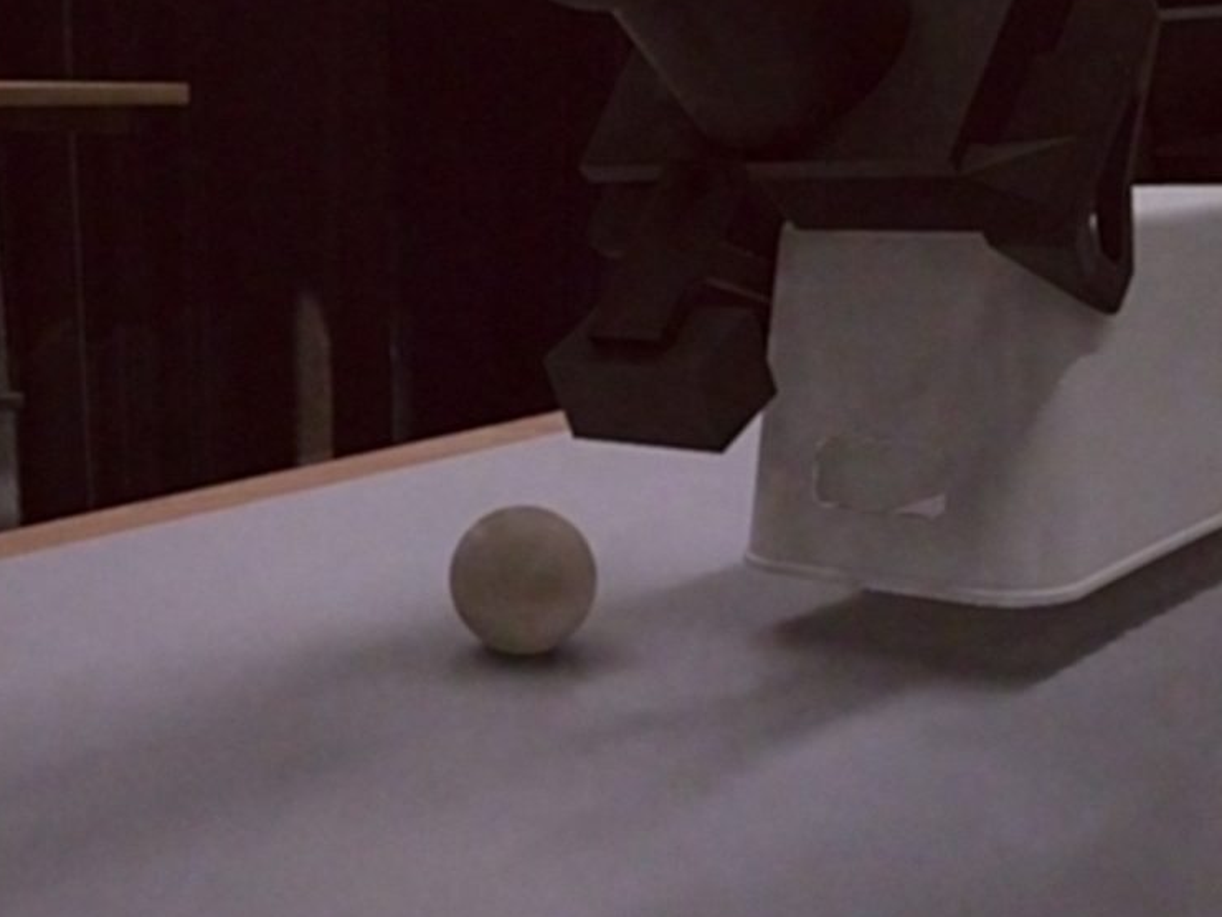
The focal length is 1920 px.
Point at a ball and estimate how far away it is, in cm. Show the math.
Pixel: (525, 593)
Endpoints: (449, 579), (597, 579)
Size in the image = 597 - 449 = 148 px
Real size ≈ 3.9 cm
Distance from the camera = focal length · real size / size in the image = 1920 · 3.9 / 148 = 50.6 cm
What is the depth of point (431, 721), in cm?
46.6
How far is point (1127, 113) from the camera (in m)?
0.45
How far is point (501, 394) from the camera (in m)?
2.33
